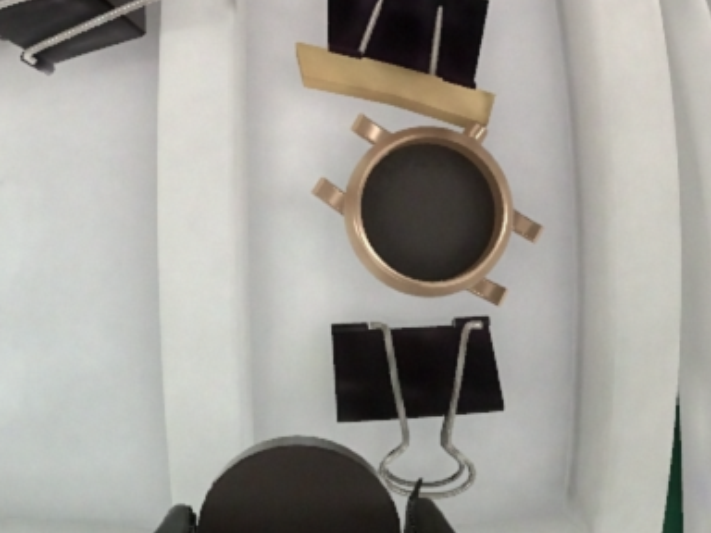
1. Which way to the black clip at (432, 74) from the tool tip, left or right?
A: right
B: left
A
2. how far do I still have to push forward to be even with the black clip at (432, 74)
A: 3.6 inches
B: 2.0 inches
A
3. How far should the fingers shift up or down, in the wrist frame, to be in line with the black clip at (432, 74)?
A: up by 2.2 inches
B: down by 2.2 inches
A
